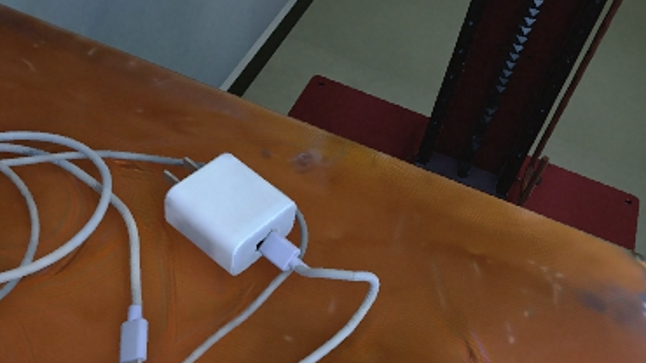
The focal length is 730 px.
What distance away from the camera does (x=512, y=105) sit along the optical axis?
94.6 centimetres

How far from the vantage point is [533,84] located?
0.913 meters

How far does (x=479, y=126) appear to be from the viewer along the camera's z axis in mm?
950

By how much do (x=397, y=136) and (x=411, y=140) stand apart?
0.023 meters

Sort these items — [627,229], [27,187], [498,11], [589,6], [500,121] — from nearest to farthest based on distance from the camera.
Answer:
[27,187]
[589,6]
[498,11]
[500,121]
[627,229]

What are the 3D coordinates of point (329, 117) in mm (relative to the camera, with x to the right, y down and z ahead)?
(10, -99, 1144)

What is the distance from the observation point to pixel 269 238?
0.331 metres

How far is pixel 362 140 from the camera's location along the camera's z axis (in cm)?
112.1

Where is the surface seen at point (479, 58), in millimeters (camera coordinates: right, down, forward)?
(199, -156, 918)

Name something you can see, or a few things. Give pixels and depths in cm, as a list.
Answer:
- usb plug (278, 243): 32.9 cm
- white charger (222, 226): 32.2 cm

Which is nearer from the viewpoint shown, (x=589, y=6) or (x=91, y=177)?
(x=91, y=177)

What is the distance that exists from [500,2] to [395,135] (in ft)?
1.082

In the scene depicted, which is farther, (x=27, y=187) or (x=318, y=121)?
(x=318, y=121)

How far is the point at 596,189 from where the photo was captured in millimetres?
1127

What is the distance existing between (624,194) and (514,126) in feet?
0.952

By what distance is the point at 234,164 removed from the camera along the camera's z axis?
34.7 cm

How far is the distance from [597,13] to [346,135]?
1.462ft

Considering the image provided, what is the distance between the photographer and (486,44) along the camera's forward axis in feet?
2.956
